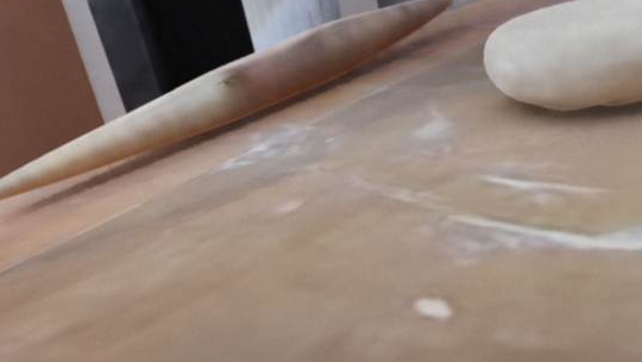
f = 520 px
Query: quick q: the rolling pin near (322, 63) farther from cam than the point at (150, 13)?
A. No B. Yes
Result: A.
Query: How far away from the viewer does the point at (466, 112) sit?
A. 214 mm B. 645 mm C. 124 mm D. 372 mm
Result: A.
Query: Which sits in front relative to the camera, the point at (637, 173) or the point at (58, 253)?
A. the point at (58, 253) B. the point at (637, 173)
Result: B.
Query: How much distance separates the camera from the point at (150, 54)?
A. 1044 mm B. 589 mm
Result: B.
Query: Is the separation between the point at (598, 37) and the camera under 70 mm?
A. No B. Yes
Result: A.
Query: Depth to the point at (146, 307), please.
A. 131 mm B. 219 mm
Result: A.
Query: Judging from the image, how far is the rolling pin near (322, 63) from the point at (466, 112)?
A. 148 mm B. 103 mm
Result: B.
